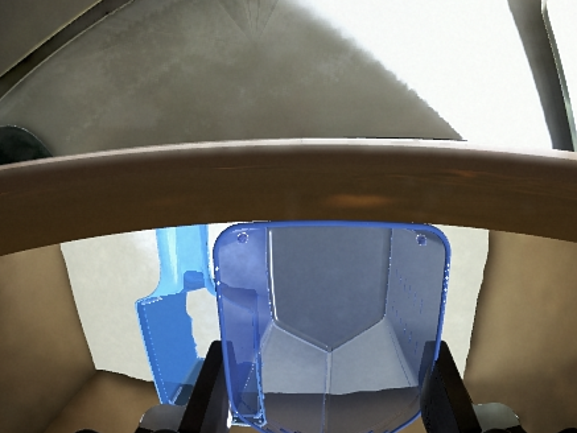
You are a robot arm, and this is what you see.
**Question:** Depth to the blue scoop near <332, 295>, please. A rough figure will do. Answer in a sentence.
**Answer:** Looking through the camera, the blue scoop near <332, 295> is about 15 centimetres away.

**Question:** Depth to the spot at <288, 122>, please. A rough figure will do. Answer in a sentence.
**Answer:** Looking through the camera, the spot at <288, 122> is about 21 centimetres away.

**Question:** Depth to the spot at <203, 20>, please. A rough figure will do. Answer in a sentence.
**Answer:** Looking through the camera, the spot at <203, 20> is about 21 centimetres away.

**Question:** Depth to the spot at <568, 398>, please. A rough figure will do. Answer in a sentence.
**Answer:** Looking through the camera, the spot at <568, 398> is about 8 centimetres away.

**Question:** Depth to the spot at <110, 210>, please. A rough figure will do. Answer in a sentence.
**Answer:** Looking through the camera, the spot at <110, 210> is about 2 centimetres away.

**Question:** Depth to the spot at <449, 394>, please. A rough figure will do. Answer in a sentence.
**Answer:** Looking through the camera, the spot at <449, 394> is about 7 centimetres away.

